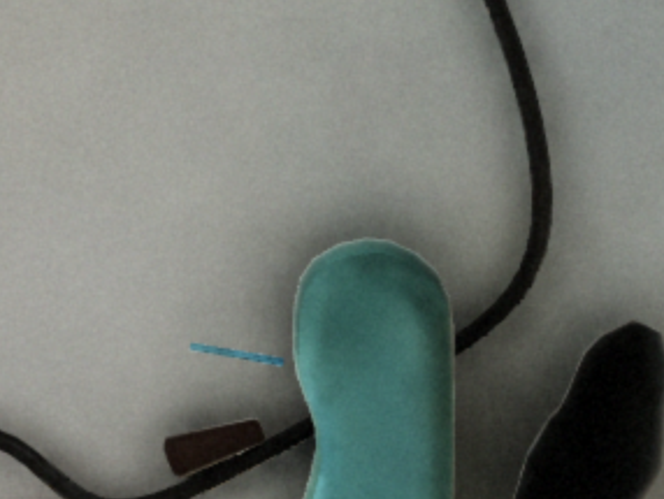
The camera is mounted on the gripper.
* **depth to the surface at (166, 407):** 27.8 cm
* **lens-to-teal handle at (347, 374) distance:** 25.4 cm
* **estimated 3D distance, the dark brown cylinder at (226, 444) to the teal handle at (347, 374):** 3.1 cm
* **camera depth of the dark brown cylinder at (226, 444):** 27.3 cm
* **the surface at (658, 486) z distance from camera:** 28.1 cm
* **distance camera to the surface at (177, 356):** 27.6 cm
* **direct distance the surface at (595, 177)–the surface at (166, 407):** 8.3 cm
